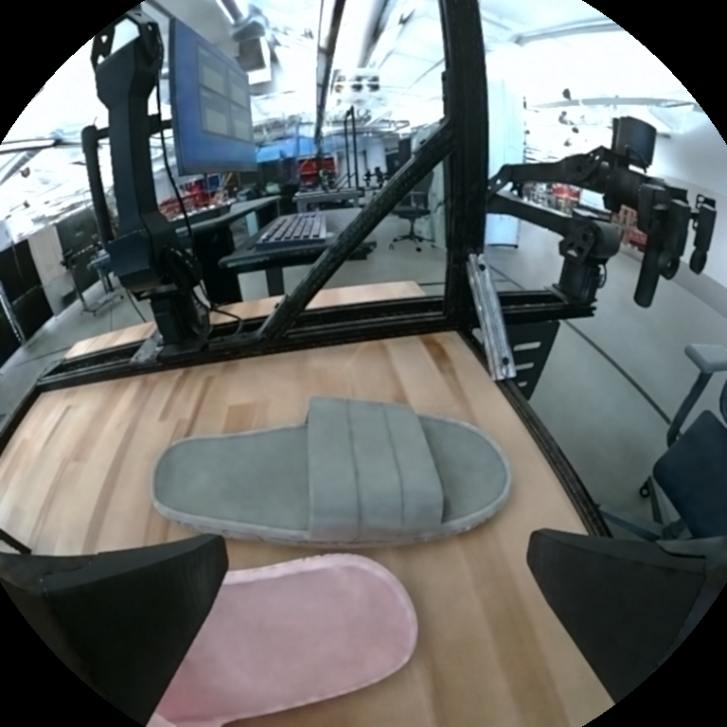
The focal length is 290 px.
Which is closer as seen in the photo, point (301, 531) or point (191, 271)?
point (301, 531)

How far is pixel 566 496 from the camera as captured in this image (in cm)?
16.9

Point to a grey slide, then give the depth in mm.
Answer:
(462, 479), 175 mm

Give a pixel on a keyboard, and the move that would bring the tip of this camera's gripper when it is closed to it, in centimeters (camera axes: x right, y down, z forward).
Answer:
(291, 236), offset (-16.7, -33.6, 53.9)

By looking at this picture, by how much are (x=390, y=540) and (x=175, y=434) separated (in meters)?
0.224

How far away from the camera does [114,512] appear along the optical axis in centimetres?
16.4

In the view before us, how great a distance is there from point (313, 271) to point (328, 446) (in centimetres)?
19.8

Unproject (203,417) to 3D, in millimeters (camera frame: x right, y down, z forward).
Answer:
(-160, 54, 259)

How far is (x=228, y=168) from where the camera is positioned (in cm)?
61.6

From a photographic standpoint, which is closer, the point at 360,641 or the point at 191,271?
the point at 360,641

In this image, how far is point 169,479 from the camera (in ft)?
0.560

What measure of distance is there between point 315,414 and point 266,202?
0.931 m

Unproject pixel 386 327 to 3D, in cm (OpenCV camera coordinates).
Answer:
(2.7, -4.3, 34.3)

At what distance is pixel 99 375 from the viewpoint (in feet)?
1.009

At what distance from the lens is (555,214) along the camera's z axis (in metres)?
0.364

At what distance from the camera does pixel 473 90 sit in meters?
0.186

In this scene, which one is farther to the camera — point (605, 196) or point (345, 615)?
point (605, 196)

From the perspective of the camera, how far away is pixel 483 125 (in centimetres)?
21.1

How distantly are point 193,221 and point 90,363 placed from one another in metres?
0.403
